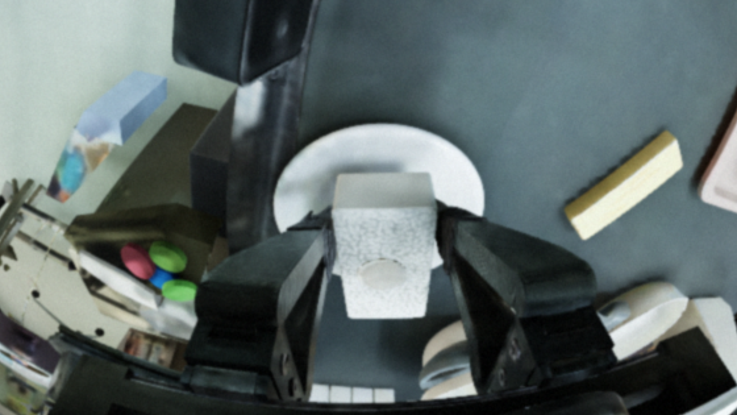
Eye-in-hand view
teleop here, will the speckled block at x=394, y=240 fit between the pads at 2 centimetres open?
nope
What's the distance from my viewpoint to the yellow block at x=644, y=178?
The camera is 0.156 metres from the yellow block at x=644, y=178.
